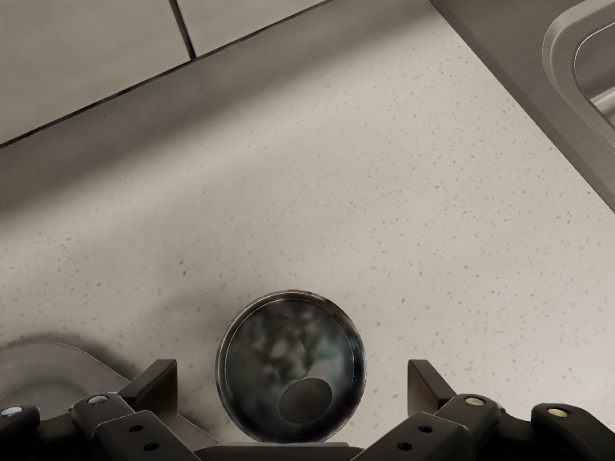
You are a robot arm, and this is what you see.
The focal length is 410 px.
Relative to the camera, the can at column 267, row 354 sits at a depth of 15.0 centimeters.
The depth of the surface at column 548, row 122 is 29.6 centimeters.
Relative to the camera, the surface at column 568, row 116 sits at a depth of 29.7 centimeters.
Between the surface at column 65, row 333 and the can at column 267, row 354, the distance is 16.9 centimeters.
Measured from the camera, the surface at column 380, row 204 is 27.9 centimeters away.
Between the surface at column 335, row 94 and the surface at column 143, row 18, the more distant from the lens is the surface at column 335, row 94.
